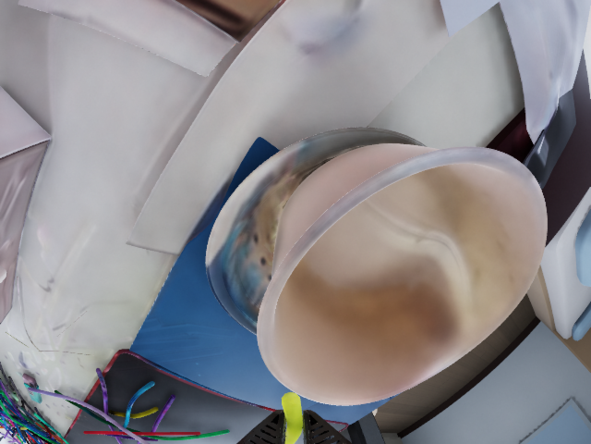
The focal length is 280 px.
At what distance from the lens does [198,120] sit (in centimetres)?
16.1

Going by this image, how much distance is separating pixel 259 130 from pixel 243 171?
1.14 inches

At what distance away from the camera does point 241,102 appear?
0.537ft

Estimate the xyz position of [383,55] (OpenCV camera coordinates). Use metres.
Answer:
(0.062, -0.116, 0.170)

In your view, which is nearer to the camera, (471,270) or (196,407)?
(471,270)

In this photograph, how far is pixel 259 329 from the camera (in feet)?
0.39

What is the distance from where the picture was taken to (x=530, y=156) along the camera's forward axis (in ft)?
0.66

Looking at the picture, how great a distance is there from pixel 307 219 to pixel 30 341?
383 millimetres

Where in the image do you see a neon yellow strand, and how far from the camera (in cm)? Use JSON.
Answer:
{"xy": [290, 413], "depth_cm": 8.0}

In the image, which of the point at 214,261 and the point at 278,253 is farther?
the point at 214,261

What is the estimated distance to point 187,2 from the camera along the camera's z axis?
0.421 ft

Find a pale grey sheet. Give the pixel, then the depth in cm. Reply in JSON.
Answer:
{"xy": [556, 49], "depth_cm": 15.4}

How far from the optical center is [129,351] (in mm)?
250

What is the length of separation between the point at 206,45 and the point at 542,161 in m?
0.32

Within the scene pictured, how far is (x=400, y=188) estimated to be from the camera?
18.2 centimetres

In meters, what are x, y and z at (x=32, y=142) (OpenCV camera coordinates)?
(-0.178, -0.053, 0.129)

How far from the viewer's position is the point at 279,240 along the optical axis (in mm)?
142

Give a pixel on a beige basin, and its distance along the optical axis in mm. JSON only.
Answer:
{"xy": [363, 326], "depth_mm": 213}

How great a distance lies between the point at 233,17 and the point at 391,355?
0.843 feet

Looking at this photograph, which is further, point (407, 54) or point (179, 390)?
point (179, 390)
